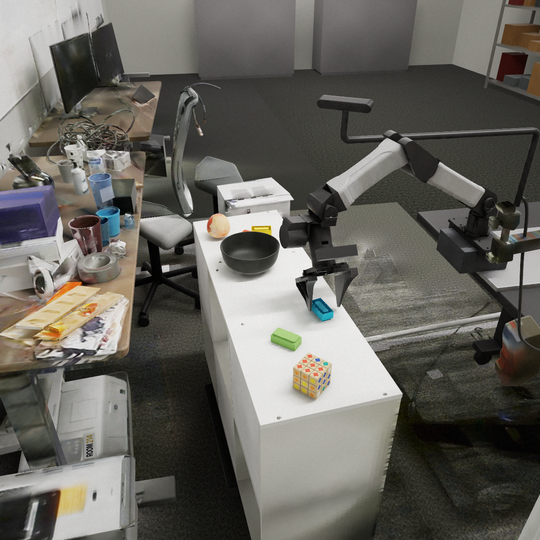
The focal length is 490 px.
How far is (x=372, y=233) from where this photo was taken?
3105 mm

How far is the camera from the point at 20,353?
1204 millimetres

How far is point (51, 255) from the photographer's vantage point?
1408mm

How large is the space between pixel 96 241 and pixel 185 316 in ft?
2.979

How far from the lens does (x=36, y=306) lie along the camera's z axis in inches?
53.91

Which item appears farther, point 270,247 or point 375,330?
point 375,330

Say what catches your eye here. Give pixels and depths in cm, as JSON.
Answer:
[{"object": "black bowl", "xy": [239, 257], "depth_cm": 143.9}, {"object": "duct tape roll", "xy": [110, 271], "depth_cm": 146.7}, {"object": "blue building block", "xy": [319, 311], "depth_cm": 118.8}, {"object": "puzzle cube", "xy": [314, 373], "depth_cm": 96.2}, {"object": "peach", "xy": [219, 228], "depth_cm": 151.2}, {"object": "wooden board", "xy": [91, 309], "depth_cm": 129.6}]

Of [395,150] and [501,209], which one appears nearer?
[501,209]

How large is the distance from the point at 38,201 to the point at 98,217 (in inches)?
8.09

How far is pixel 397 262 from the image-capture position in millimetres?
2804

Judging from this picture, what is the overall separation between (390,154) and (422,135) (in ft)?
1.761

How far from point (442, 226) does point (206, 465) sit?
1132 millimetres

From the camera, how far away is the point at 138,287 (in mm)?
2588

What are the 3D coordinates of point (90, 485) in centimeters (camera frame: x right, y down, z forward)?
(-48.6, 58.6, 134.1)

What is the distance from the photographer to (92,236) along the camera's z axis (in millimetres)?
1512

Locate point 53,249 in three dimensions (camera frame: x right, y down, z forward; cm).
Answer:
(-61.4, -5.8, 140.2)

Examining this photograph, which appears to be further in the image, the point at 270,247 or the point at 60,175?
the point at 60,175

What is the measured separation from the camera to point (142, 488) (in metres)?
1.567
